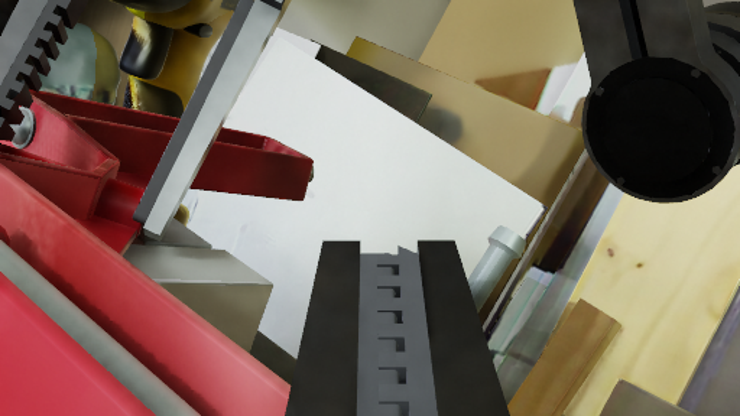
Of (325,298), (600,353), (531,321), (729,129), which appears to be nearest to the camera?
(325,298)

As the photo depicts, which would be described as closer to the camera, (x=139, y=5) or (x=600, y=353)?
(x=139, y=5)

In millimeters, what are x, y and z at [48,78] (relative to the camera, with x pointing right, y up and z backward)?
(-561, 226, -1453)

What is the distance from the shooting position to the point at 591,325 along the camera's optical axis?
1297 millimetres

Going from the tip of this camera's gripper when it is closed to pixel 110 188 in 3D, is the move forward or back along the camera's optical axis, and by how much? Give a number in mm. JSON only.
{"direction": "forward", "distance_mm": 92}

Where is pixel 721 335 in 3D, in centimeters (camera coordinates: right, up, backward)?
(57.3, -20.8, -135.6)

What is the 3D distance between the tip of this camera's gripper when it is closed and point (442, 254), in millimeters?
8

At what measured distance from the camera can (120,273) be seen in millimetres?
117

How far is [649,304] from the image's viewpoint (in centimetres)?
132.0

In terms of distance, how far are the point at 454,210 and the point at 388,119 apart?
22.1cm

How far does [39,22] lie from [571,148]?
1345 mm

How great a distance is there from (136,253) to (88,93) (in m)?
1.406

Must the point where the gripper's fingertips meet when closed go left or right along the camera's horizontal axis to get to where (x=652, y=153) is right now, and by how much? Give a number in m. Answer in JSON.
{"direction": "right", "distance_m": 0.110}

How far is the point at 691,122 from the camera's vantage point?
0.317 meters

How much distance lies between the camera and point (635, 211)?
1.372 metres

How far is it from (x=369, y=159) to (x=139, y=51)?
1.091 m

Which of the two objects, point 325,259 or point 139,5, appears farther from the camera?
point 139,5

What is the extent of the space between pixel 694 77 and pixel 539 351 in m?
1.172

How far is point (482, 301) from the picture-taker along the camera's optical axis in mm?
85

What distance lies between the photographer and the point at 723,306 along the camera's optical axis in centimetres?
126.4

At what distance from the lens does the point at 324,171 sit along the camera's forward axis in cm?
151.5

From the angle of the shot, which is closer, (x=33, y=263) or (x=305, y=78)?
(x=33, y=263)

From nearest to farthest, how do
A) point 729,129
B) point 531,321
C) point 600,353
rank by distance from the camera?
point 729,129, point 600,353, point 531,321

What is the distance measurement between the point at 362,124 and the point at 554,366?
537 millimetres

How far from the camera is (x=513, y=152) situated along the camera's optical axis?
1507 mm

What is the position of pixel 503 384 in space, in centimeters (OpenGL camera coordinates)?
(23.2, -30.7, -144.2)

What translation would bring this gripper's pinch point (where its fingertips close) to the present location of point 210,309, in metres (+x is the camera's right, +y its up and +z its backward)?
(-0.034, -0.012, -0.090)
